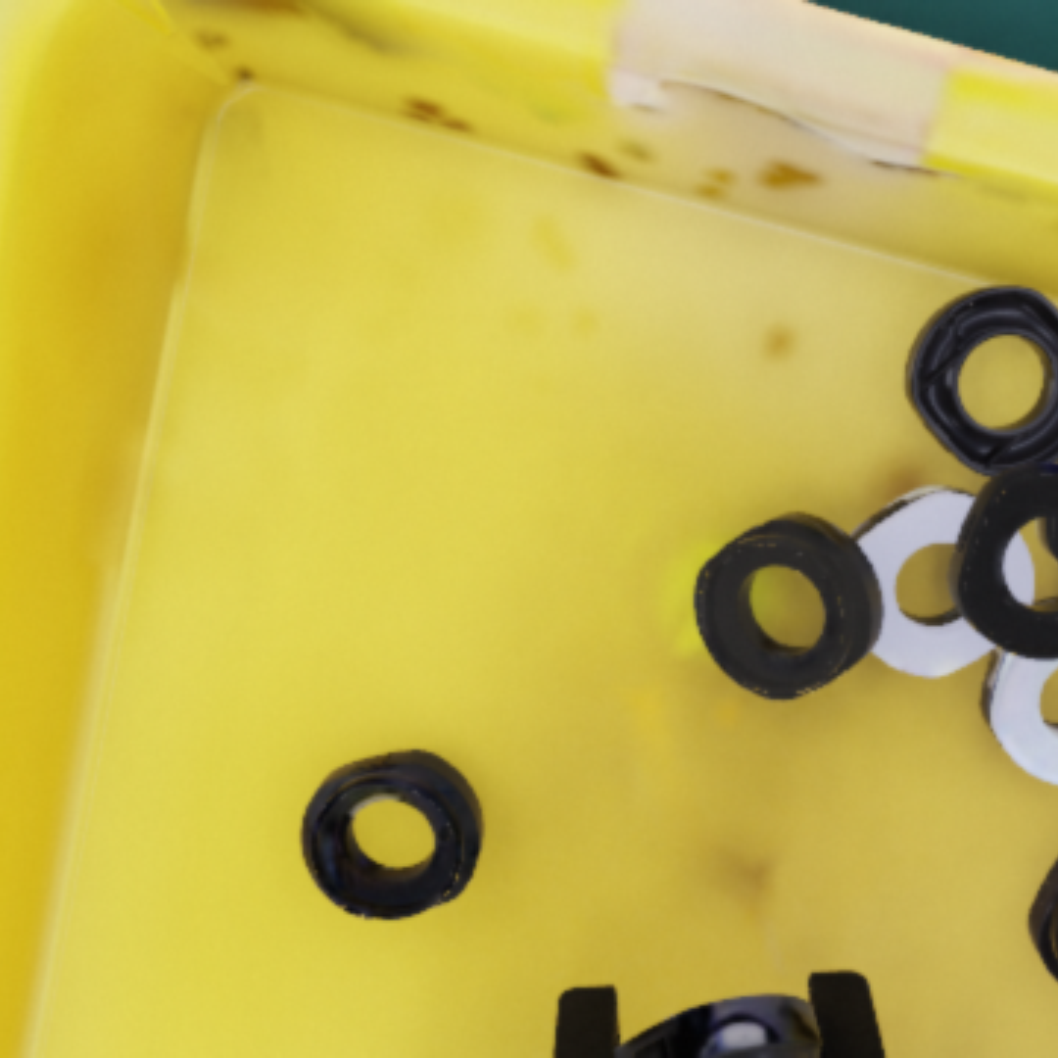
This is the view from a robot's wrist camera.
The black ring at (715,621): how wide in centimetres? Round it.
3 cm
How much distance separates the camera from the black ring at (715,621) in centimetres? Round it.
19 cm
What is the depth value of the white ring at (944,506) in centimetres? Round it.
18 cm
